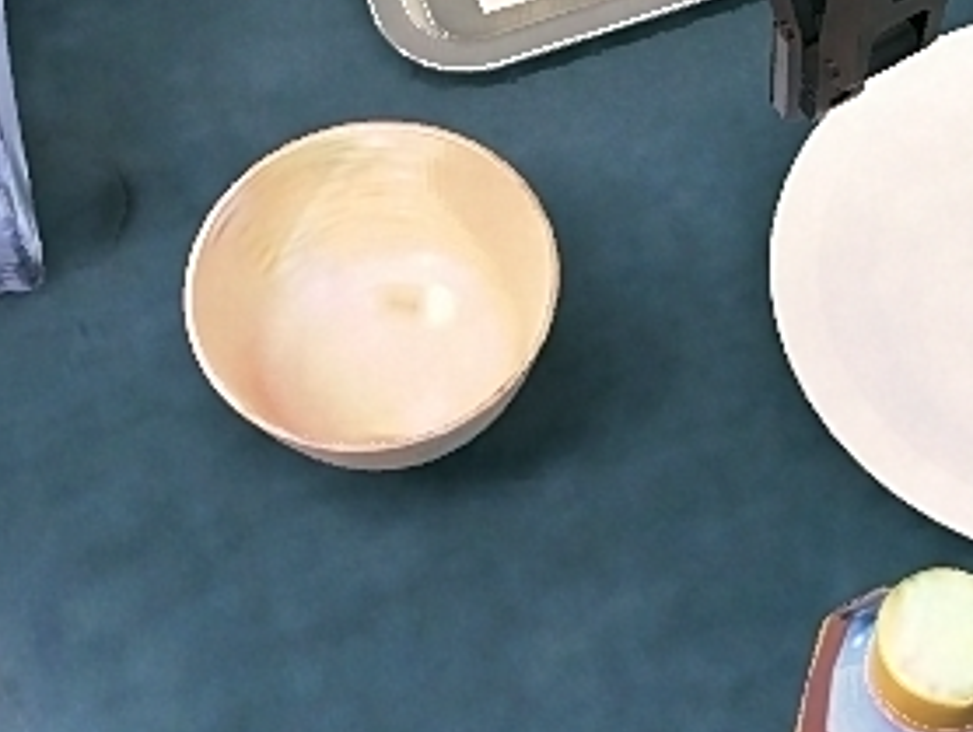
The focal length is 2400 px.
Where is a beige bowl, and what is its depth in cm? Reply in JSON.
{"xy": [421, 334], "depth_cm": 81.1}
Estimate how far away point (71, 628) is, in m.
0.766
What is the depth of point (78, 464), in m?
0.799
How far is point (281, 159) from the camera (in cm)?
79.3
